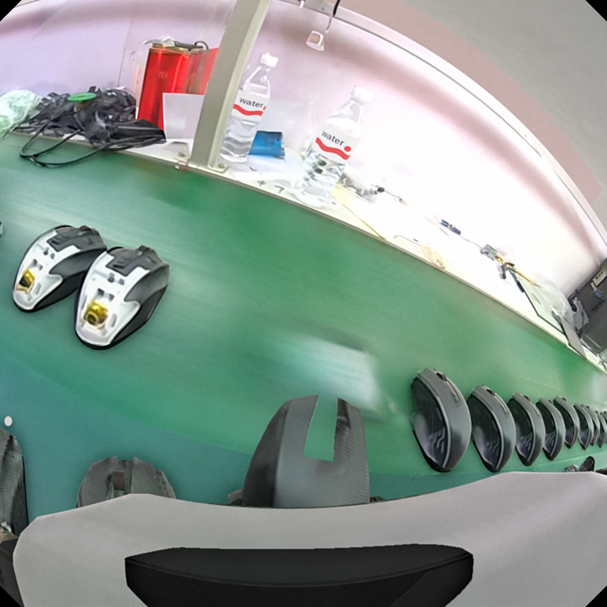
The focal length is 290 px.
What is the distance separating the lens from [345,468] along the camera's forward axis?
113mm

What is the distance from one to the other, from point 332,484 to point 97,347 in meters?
0.206

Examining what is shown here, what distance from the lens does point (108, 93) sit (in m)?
0.448

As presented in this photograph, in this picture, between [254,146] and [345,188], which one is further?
[345,188]

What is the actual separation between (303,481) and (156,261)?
0.232 m

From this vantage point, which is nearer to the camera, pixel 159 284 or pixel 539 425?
pixel 159 284

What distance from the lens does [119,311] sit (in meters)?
0.199

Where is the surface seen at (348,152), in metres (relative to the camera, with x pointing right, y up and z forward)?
(0.073, 0.244, 0.414)

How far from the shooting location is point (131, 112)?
0.476 m

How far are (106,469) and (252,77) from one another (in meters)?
0.571

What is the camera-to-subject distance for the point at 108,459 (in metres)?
0.135

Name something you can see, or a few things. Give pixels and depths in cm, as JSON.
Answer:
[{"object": "clear water bottle", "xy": [326, 159], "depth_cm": 42.0}, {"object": "dark computer mouse", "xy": [489, 414], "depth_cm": 27.3}, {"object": "grey mouse shell", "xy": [338, 482], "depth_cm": 10.8}]

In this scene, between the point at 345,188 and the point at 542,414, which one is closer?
the point at 542,414

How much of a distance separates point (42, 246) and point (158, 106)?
443mm

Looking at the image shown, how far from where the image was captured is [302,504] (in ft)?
0.329

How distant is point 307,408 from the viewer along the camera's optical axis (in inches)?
5.88

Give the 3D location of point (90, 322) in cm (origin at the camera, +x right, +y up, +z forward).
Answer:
(-17.3, -1.6, 18.6)

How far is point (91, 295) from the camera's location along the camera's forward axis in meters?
0.190
